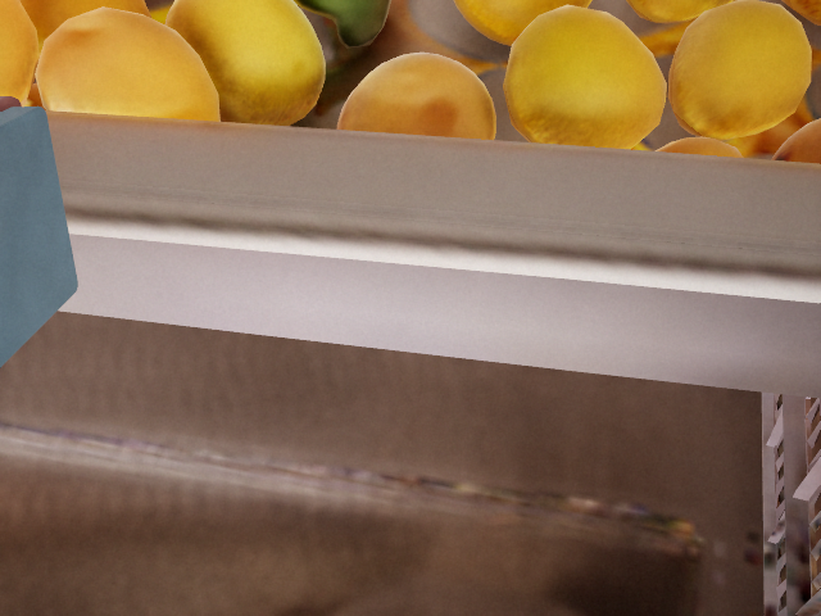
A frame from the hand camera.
Q1. Test item: indicate whether the spot at pixel (x=626, y=113) is located left or right of the gripper.
A1. right

Q2. sideways move needed to align with the spot at pixel (x=163, y=64) (centimetres)? No need to be exact. Write numbers in words.
A2. seven centimetres to the left

Q3. Does the ray from the fingers go within 4 centimetres of the spot at pixel (x=386, y=84)? Reply YES or NO.
A3. YES

Q4. From where this photo was taken, how far away is the spot at pixel (x=386, y=84) (centimetres)? No need to be exact. Write numbers in words.
A4. twenty-four centimetres

